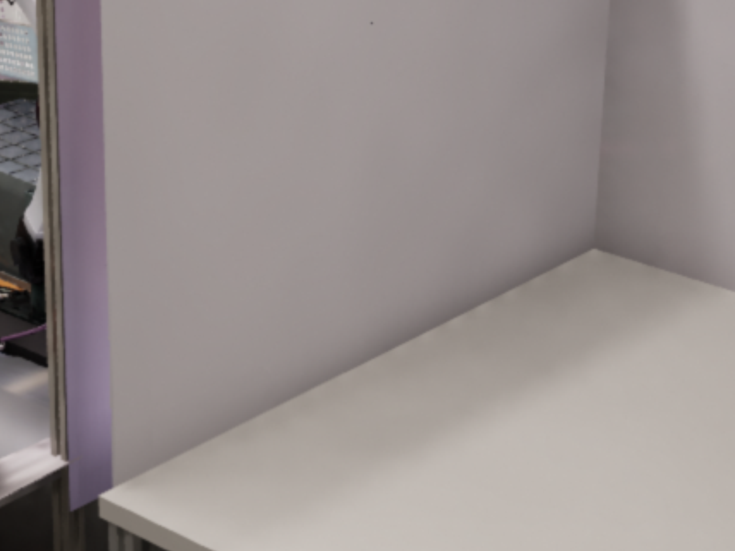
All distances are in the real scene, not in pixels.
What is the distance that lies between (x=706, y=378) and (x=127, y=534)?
0.86 m

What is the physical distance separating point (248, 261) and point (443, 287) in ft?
1.50

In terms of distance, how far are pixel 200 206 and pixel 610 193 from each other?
93.3 centimetres

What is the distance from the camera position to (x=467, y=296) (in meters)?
3.15

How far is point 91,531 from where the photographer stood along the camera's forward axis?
158.89 inches

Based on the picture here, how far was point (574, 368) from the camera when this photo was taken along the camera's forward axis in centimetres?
299.0

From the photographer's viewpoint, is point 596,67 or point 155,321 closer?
point 155,321

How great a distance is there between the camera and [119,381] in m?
2.59

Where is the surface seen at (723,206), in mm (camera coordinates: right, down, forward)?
(534, -104, 3219)

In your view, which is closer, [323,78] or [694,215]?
[323,78]

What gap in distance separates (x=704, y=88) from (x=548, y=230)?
322 millimetres

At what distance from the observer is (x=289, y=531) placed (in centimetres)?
255.2

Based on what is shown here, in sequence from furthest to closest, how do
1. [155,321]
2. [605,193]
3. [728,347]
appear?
[605,193] > [728,347] > [155,321]

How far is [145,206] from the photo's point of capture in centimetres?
254.3

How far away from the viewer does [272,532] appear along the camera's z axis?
2.55 m

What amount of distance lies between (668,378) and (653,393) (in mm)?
57

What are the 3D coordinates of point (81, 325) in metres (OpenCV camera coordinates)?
(-0.358, 0.063, 2.640)

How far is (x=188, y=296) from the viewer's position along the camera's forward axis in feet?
8.70

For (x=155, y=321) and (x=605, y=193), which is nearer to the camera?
(x=155, y=321)

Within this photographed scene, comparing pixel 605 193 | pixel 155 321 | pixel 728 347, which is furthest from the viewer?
pixel 605 193

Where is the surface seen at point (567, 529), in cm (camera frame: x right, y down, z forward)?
(23.9, 30.5, 257.7)

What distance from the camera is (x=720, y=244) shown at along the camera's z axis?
10.642ft

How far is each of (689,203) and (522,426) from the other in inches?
23.80
